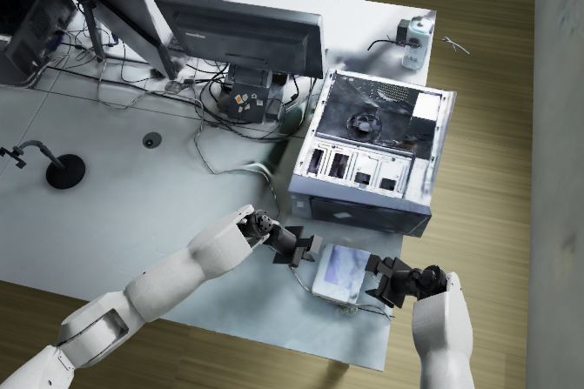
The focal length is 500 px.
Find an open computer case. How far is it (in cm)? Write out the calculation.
Position in the image: (397, 128)
Edge pixels: (355, 226), (385, 78)
Span in pixels = √((385 − 355)² + (226 − 78)²) = 151 px
Physical span ≈ 42.8 cm
Distance from the camera = focal length × physical span ÷ span in pixels = 500 × 42.8 ÷ 151 = 141.7 cm
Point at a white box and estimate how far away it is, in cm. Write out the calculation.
Position in the image: (334, 270)
Edge pixels: (332, 300), (348, 247)
Span in pixels = √((348 − 332)² + (300 − 247)²) = 55 px
Physical span ≈ 14.3 cm
Distance from the camera = focal length × physical span ÷ span in pixels = 500 × 14.3 ÷ 55 = 130.0 cm
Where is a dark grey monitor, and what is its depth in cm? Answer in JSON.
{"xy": [292, 43], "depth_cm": 128.2}
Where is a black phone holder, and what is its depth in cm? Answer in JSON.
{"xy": [68, 174], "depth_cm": 145.8}
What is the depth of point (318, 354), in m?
1.229
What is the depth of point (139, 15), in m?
1.364
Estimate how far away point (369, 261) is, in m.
1.170
